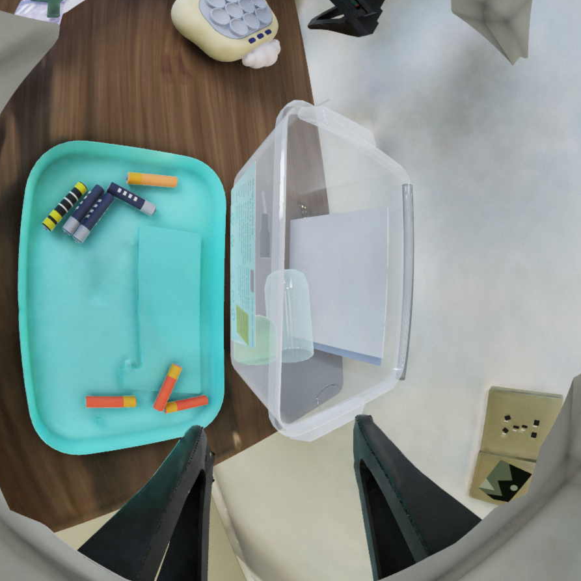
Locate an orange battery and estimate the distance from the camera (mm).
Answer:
(137, 179), 226 mm

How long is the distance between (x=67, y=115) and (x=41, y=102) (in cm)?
2.7

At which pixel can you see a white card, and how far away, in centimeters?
(348, 292), 31.4 centimeters

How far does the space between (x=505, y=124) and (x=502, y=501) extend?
425 millimetres

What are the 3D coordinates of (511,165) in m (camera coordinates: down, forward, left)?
(-0.116, 0.239, -0.208)

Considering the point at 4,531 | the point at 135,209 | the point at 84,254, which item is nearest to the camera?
the point at 4,531

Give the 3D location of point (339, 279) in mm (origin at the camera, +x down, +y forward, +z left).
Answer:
(-11, 319, -49)

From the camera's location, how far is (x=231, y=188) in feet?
0.983

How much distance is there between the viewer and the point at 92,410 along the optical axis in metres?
0.217

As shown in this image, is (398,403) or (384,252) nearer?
(384,252)

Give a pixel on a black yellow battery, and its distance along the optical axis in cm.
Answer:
(56, 217), 18.4 cm

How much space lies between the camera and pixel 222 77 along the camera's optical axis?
27.9 cm

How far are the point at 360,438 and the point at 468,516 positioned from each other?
0.143ft

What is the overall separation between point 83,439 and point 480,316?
0.390 metres

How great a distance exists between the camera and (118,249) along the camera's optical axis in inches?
9.01

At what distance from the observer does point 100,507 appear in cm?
21.7

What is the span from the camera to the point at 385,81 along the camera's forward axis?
1.006 ft

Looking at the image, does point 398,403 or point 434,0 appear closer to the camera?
point 434,0

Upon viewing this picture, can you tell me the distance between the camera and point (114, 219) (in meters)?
0.224

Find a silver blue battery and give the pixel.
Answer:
(122,196)

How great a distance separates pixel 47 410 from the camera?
19.0 cm

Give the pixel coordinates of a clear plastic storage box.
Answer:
[332,388]
